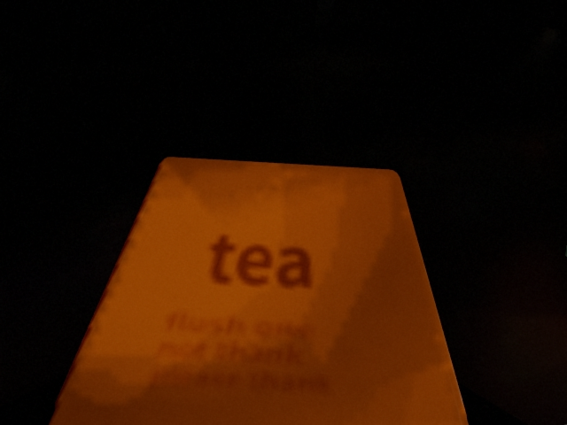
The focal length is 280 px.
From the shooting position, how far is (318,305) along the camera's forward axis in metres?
0.066

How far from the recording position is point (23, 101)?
0.256m

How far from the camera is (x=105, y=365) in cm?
5.7

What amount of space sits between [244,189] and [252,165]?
0.011 m

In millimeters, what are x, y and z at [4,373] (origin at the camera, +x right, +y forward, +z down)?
(-127, 129, 73)

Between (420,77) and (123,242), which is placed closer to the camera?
(123,242)

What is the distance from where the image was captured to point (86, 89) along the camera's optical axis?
27.1 cm

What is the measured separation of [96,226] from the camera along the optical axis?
178 millimetres

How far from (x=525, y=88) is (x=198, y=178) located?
0.378 metres

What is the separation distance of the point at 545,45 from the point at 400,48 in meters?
0.201

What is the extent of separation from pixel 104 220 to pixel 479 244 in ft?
0.788

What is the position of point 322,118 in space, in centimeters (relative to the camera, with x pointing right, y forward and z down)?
(3.5, 25.7, -8.6)

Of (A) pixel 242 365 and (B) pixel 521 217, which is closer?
(A) pixel 242 365

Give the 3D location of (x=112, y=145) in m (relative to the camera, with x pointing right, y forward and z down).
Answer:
(-0.135, 0.224, -0.053)

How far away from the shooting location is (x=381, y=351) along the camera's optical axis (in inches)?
2.40

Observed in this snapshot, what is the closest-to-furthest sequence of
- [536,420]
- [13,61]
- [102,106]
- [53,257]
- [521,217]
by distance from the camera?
[536,420] → [53,257] → [521,217] → [102,106] → [13,61]

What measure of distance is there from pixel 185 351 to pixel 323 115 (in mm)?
239

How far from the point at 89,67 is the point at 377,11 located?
13.14 inches

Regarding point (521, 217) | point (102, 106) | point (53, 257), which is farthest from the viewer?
point (102, 106)

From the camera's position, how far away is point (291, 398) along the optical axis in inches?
2.17

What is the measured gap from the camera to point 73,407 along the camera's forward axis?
5.3cm

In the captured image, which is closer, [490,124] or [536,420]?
[536,420]

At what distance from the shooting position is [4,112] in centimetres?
24.5
